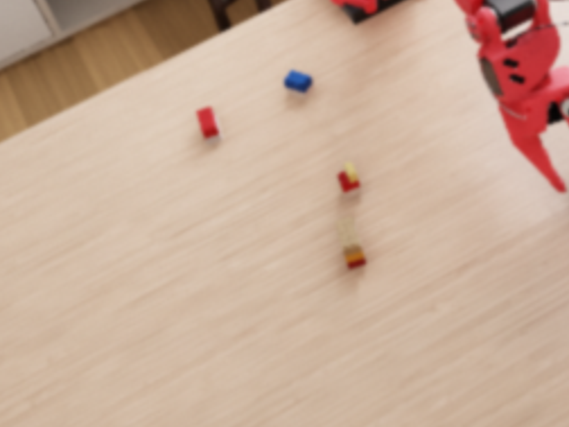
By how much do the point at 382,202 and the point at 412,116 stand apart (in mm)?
104

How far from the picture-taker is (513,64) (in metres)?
0.806

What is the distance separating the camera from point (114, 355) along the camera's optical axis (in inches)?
35.52

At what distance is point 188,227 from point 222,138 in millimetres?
106

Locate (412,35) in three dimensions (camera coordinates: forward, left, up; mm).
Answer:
(1054, -131, 183)

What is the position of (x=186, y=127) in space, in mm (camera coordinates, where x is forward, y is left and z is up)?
(1049, 99, 86)

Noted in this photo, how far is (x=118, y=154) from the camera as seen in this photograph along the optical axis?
104.8 centimetres

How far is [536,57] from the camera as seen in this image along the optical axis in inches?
31.72

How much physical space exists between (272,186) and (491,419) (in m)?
0.310

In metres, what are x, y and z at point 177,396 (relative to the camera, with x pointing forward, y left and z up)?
(0.863, 0.087, -0.148)

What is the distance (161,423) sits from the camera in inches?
33.53

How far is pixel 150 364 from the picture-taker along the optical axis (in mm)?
888

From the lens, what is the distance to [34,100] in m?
2.266

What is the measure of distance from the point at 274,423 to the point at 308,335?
8.0cm

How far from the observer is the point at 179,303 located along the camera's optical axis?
91.9 centimetres

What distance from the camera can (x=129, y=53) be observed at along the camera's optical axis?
228.9 cm
